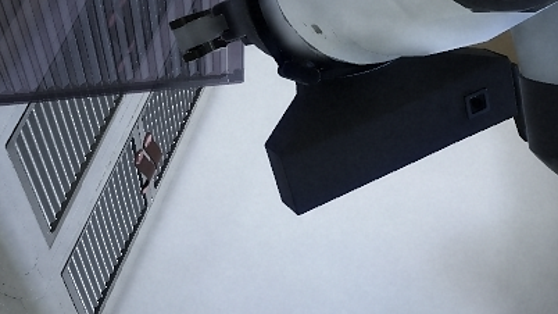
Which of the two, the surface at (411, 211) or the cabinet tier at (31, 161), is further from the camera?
the surface at (411, 211)

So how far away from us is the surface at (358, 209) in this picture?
4.4 ft

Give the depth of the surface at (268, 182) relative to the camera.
4.5 ft

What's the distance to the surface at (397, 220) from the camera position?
4.4 ft

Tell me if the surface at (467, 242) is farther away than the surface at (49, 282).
yes

